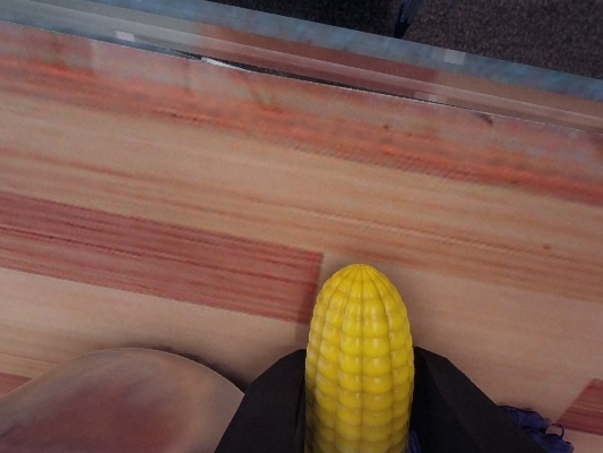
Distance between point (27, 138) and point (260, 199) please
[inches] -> It comes to 2.7 inches.
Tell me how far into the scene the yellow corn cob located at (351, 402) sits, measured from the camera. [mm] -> Its depth is about 55 millimetres.
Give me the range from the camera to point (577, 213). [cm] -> Estimated at 5.8 centimetres.
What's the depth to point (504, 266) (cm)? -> It's roughly 6.6 centimetres from the lens.
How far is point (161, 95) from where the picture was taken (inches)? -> About 2.6 inches from the camera.
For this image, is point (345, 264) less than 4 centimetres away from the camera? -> no
